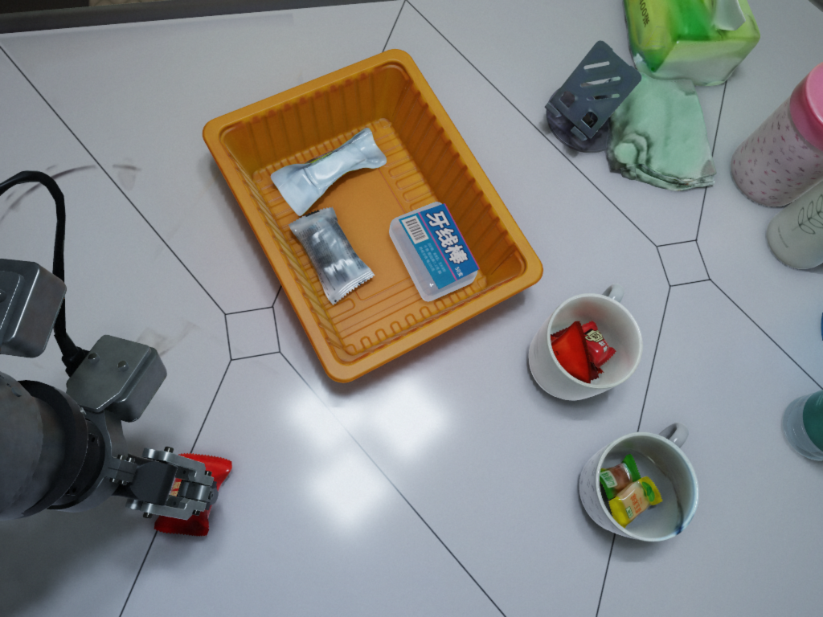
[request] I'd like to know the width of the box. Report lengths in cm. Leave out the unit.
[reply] 5.8
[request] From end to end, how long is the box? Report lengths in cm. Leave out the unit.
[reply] 8.2
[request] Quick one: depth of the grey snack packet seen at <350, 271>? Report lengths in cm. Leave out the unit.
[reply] 62.4
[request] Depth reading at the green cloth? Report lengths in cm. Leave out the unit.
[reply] 70.1
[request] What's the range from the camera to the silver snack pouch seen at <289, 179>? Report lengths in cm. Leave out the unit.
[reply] 65.3
